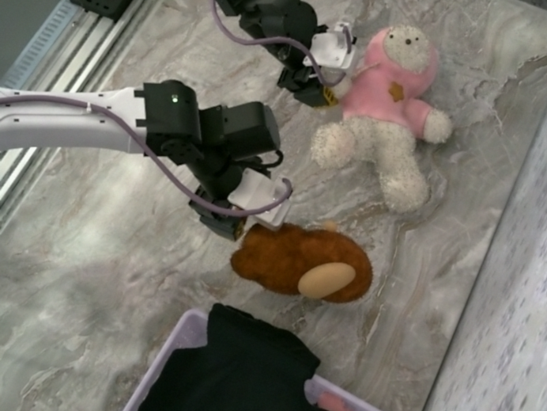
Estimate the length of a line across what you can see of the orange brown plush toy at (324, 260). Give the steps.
True size ≈ 18.3 cm
Edges: (239, 246), (372, 269)
Apparent size = √((372 − 239)² + (269 − 246)²) = 135 px
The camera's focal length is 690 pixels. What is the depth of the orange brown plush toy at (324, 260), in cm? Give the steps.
Depth = focal length × true size / apparent size = 690 × 18.3 / 135 = 93.5 cm
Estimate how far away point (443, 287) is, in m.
1.06
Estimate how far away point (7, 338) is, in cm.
103.6
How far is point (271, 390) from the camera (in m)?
0.92
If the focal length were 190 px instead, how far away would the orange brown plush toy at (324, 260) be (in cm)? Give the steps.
Depth = focal length × true size / apparent size = 190 × 18.3 / 135 = 25.8 cm
